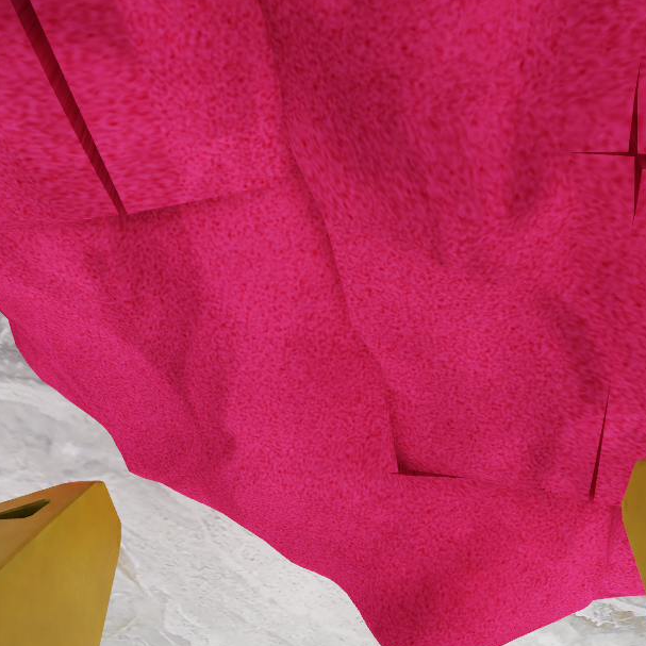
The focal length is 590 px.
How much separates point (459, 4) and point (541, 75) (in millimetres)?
15

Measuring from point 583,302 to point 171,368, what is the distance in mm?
87

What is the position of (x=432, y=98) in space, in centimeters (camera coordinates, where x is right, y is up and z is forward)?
(1.6, 3.1, 8.6)

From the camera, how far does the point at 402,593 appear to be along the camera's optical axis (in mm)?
138

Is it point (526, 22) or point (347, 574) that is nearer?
point (526, 22)

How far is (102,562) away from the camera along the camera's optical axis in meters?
0.091

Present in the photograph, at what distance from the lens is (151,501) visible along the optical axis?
0.234m

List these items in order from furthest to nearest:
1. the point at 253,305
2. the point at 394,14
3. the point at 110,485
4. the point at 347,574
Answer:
the point at 110,485 → the point at 347,574 → the point at 253,305 → the point at 394,14

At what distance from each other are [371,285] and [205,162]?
36mm

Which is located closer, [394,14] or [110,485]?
[394,14]

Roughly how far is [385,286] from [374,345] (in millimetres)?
16

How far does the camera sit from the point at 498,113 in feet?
0.287

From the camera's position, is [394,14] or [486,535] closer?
[394,14]

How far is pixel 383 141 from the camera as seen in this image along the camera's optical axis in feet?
0.299

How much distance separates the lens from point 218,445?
0.463 ft

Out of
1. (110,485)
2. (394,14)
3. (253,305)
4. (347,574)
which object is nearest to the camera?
(394,14)

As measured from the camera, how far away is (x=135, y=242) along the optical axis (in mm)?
117

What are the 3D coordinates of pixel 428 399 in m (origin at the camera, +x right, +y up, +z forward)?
(0.023, -0.017, 0.125)

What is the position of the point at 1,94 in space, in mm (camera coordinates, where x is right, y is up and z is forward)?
(-45, 32, 89)

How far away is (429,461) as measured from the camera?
0.439 feet

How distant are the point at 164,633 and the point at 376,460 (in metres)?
0.194

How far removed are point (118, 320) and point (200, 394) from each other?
24 millimetres

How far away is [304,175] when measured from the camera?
0.102 meters
